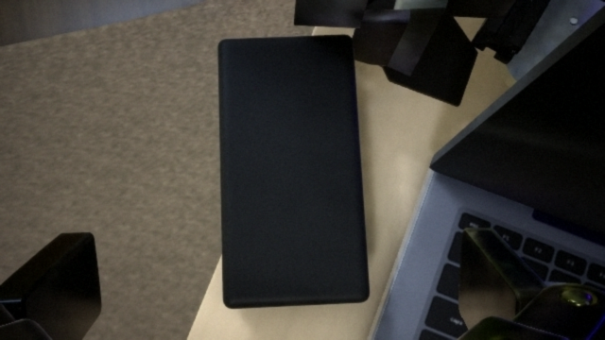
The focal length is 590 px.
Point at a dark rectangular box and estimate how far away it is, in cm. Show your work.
Location: (285, 107)
Endpoints: (287, 36), (296, 305)
Apparent span = √((296 - 287)² + (305 - 36)²) = 269 px
True span ≈ 14.3 cm
Depth = focal length · true span / apparent span = 590 · 14.3 / 269 = 31.4 cm
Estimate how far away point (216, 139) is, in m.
1.113
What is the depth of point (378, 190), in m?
0.356
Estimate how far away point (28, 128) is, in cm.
110.2
